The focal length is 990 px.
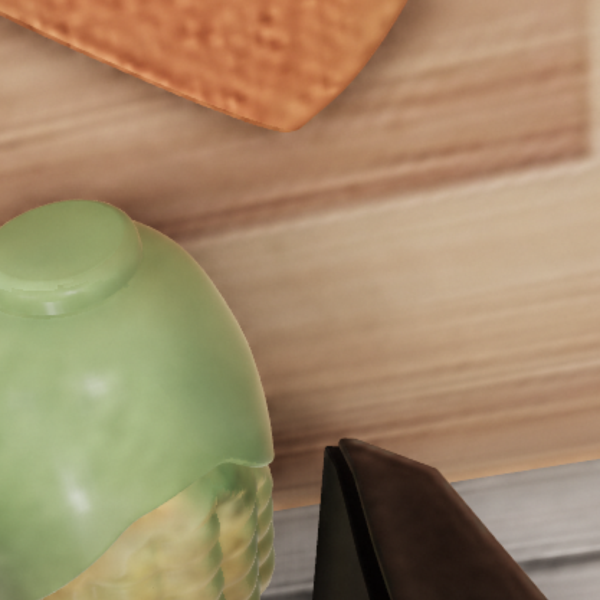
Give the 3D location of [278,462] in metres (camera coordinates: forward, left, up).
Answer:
(0.138, 0.003, -0.022)

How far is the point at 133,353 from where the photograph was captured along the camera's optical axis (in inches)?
3.42

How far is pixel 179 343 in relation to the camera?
0.09m

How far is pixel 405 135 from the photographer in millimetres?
109

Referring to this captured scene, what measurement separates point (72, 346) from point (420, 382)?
2.30 inches

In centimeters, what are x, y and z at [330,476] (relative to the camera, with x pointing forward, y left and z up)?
(10.9, -0.3, -1.9)

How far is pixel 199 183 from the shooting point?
110 mm

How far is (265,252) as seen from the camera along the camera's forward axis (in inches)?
4.59

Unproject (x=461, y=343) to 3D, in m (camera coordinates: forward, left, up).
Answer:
(0.128, -0.020, -0.005)

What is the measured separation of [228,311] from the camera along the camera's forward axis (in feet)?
0.33

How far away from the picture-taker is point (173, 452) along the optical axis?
9.0 cm

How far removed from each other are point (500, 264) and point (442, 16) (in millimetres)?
33

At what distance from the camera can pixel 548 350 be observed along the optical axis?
13.0cm

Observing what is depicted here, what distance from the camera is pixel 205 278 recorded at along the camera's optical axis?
0.10 meters
